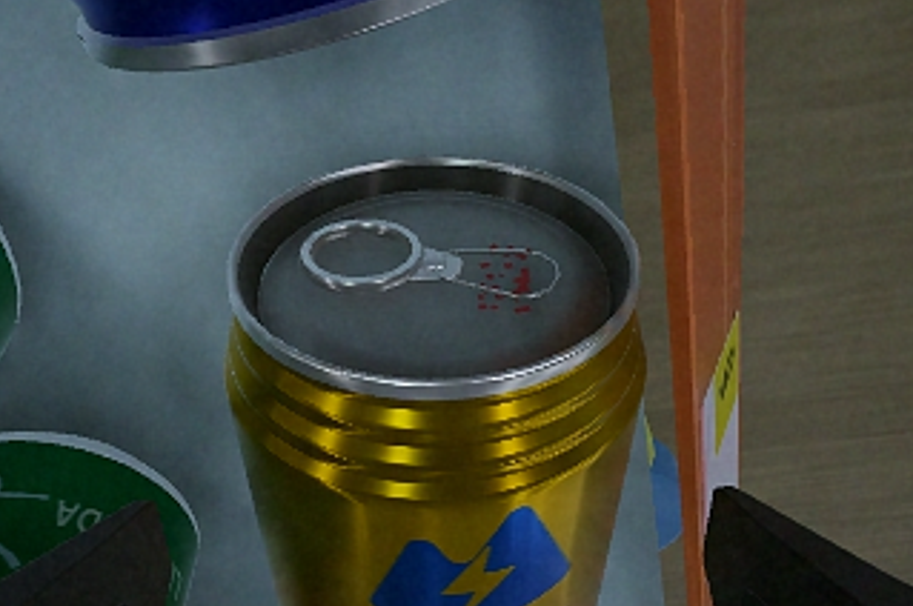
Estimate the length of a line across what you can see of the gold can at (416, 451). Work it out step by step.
Real size ≈ 5.4 cm
Opposite edges: (241, 451), (629, 451)
Size in pixels = 629 - 241 = 388 px
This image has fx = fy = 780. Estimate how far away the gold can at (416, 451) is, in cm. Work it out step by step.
Depth = focal length * real size / size in pixels = 780 * 5.4 / 388 = 10.9 cm
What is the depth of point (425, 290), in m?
0.111
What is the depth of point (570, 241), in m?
0.121
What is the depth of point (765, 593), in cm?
9.4
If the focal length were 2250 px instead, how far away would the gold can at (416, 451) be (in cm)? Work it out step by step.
Depth = focal length * real size / size in pixels = 2250 * 5.4 / 388 = 31.3 cm
